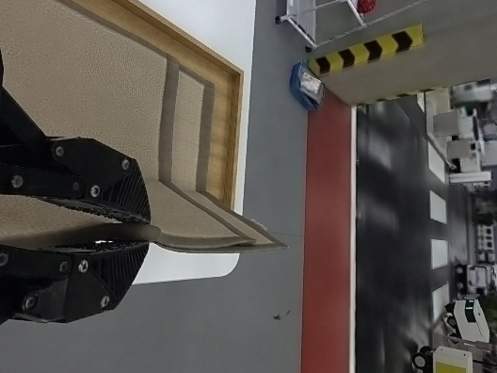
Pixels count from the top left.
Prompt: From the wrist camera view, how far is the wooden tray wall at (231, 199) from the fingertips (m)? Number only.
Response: 0.290

